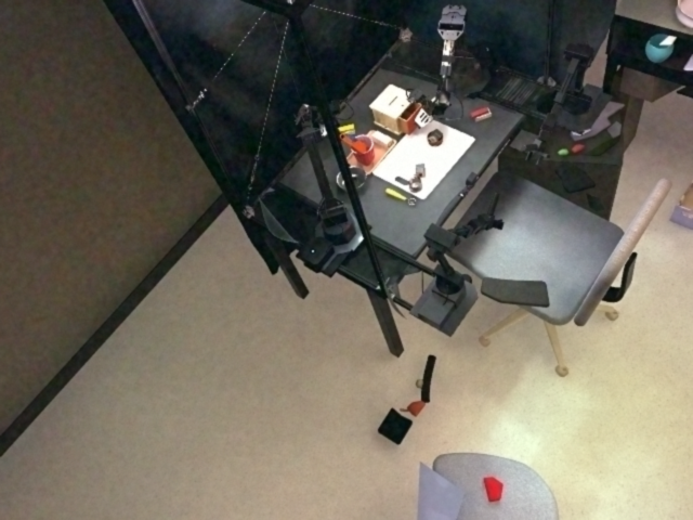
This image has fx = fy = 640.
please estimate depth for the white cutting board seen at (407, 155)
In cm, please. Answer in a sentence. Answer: The distance between the camera and the white cutting board seen at (407, 155) comes out to 272 centimetres.
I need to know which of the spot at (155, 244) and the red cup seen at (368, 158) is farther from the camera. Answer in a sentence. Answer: Between the spot at (155, 244) and the red cup seen at (368, 158), the more distant from the lens is the spot at (155, 244).
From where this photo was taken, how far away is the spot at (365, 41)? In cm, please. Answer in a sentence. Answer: The image puts the spot at (365, 41) at a depth of 290 centimetres.
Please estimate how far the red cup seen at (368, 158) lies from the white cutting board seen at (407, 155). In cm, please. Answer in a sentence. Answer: Measured in 3D, the distance from the red cup seen at (368, 158) to the white cutting board seen at (407, 155) is 17 centimetres.
